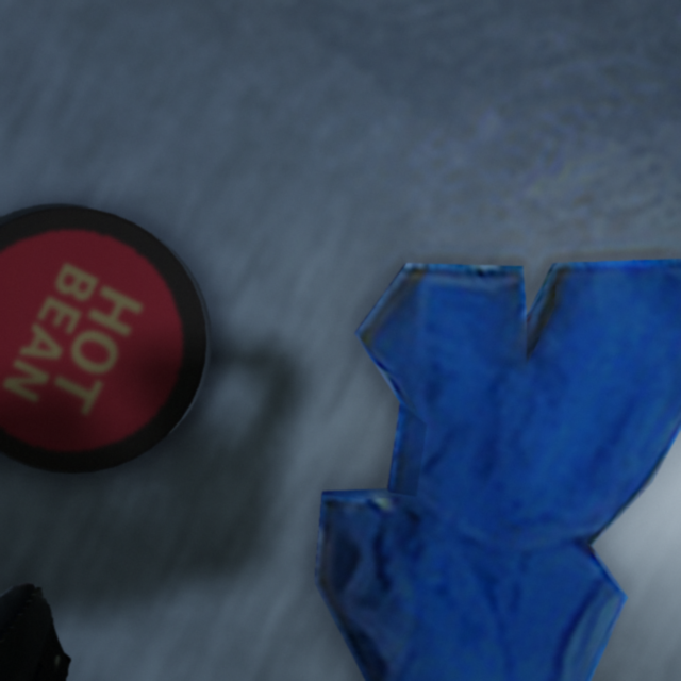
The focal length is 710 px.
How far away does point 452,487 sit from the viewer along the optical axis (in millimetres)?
197

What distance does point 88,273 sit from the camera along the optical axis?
188 millimetres

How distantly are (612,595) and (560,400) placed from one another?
5.8 cm

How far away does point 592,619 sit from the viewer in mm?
200

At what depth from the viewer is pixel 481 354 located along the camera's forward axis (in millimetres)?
196

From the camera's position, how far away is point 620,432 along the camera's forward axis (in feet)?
0.65

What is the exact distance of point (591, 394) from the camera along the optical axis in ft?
0.65

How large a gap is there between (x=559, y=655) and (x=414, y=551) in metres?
0.05

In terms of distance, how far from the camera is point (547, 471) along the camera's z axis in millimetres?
198

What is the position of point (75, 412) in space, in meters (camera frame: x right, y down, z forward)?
(-0.071, 0.019, 0.189)

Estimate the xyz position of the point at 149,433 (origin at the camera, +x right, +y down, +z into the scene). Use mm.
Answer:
(-51, 25, 190)

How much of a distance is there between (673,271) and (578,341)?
3.5 cm

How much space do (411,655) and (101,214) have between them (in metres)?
0.15

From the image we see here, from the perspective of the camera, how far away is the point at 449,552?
19.8 centimetres
